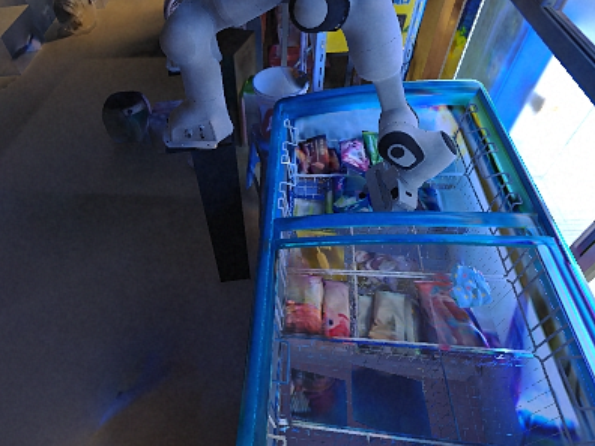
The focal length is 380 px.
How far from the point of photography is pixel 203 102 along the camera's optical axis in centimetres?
104.2

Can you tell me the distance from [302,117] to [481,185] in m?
0.59

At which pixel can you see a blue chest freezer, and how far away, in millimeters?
(431, 105), 1338 millimeters

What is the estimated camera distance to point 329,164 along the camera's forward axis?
136.4cm

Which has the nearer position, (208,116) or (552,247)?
(552,247)

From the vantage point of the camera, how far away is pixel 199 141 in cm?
113.1

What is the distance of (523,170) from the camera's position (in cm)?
108.0

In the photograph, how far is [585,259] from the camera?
102.0 centimetres

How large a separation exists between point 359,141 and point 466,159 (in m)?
0.33

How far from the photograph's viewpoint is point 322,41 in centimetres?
127.6

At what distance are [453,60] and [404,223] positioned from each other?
120.3cm

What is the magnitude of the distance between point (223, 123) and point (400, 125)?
19.38 inches

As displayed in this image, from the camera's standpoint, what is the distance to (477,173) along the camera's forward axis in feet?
4.11

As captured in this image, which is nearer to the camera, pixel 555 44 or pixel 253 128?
pixel 555 44

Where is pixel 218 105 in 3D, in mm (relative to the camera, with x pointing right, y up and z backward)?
(-231, 340, -1075)

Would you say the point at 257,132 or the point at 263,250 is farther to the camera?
the point at 257,132

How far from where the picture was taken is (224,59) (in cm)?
192.8

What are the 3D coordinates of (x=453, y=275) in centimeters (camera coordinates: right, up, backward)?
(30.5, -10.4, -85.5)
